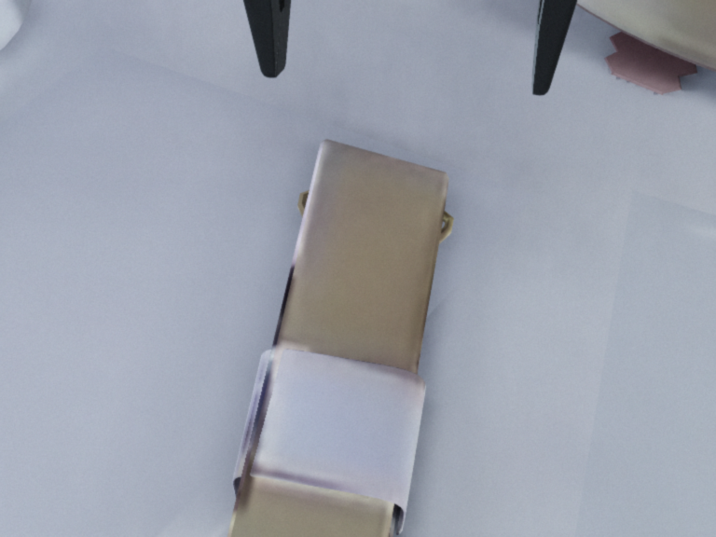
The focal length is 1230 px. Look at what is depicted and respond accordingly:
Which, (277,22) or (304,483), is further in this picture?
(304,483)

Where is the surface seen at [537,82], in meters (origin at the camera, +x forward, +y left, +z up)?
(0.282, -0.041, 0.043)

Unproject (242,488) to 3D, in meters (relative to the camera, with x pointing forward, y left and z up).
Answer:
(0.353, 0.033, -0.063)

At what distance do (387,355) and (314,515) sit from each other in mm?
55

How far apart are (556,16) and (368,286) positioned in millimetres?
137

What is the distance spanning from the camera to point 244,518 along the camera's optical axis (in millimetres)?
349

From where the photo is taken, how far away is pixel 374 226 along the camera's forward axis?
0.398 metres

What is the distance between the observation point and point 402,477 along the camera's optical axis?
35.7cm

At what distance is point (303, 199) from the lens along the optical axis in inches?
16.29

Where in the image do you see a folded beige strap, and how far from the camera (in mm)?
(358, 223), 398 mm

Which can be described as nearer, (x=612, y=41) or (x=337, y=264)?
(x=337, y=264)

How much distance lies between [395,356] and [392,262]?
0.033m

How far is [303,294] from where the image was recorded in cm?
38.2

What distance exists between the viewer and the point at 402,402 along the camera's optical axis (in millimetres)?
366

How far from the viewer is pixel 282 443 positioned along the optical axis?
35.8cm

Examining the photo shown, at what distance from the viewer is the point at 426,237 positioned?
397 mm

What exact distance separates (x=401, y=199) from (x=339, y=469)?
0.318 ft

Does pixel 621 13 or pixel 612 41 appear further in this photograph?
pixel 612 41
